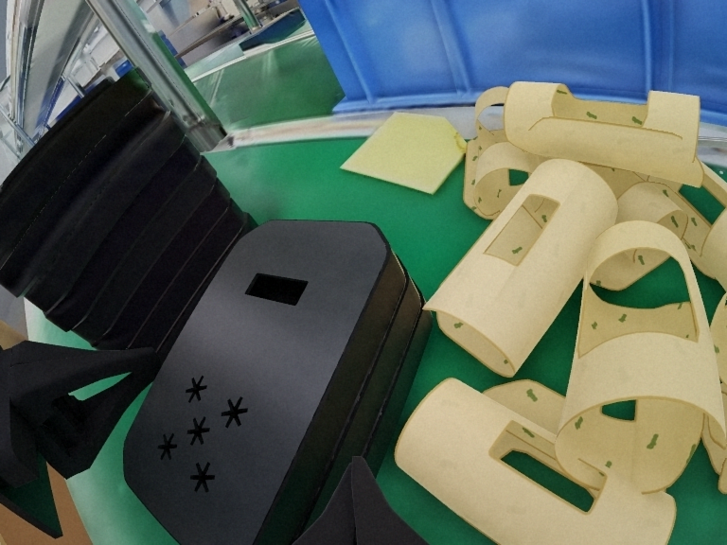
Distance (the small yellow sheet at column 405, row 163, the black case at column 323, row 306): 160mm
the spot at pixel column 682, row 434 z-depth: 72mm
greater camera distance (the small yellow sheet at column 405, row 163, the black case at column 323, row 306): The small yellow sheet
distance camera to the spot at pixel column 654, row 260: 139mm
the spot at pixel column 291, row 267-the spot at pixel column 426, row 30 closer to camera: The spot at pixel column 291, row 267
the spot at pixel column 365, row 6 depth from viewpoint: 253mm
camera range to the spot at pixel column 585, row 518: 69mm
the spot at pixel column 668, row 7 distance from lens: 130mm
